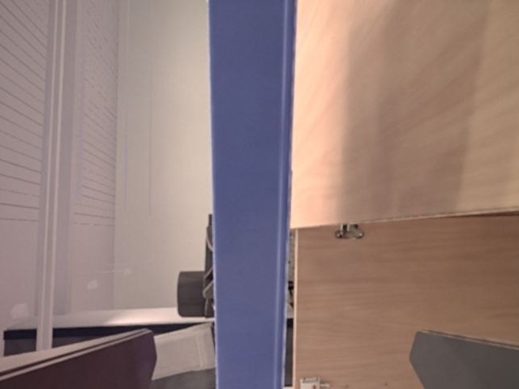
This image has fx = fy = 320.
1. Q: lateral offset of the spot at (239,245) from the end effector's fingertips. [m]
0.014 m to the left or so.
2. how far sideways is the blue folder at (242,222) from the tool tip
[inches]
Looks like 0.5 in to the left.
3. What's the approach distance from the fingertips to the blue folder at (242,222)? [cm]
Something like 6.4 cm.
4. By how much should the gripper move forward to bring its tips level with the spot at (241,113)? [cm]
Estimated 7.3 cm.
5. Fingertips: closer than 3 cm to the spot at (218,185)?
Nope
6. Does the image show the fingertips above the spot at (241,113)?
Nope.
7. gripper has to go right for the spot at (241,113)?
Nope
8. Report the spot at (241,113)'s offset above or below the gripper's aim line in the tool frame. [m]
Go 0.052 m up.
